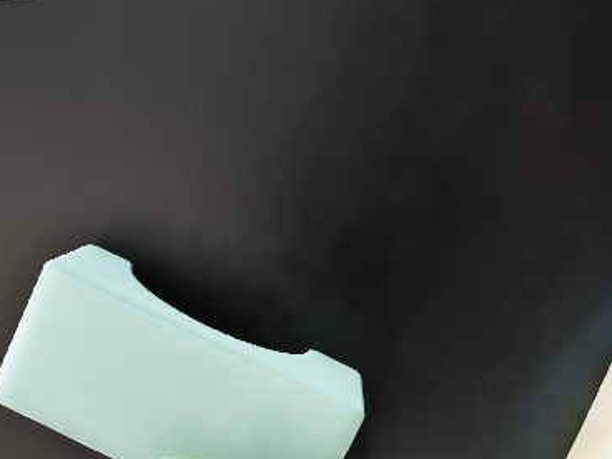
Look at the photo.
Tell me how far into the scene the pale block at pixel (197, 404) sits, measured from the camera. Measure in mm.

148 millimeters

What's the depth of point (453, 113) in this frame? Measure in mm.

170 millimeters

In this photo, does point (122, 315) lie less than 200 millimeters from the point the shot was taken from? Reply YES or NO.

YES

What's the camera's distance to point (409, 9)? Measure in mm.

169 millimeters

Say the depth of point (601, 404). Measure in mm.

175 millimeters

How distant is point (453, 113) from the pale block at pixel (197, 404)? Measure in mm.

74 millimeters

Please determine how far apart point (122, 315) and point (409, 9) are. Measure in mm.

80 millimeters

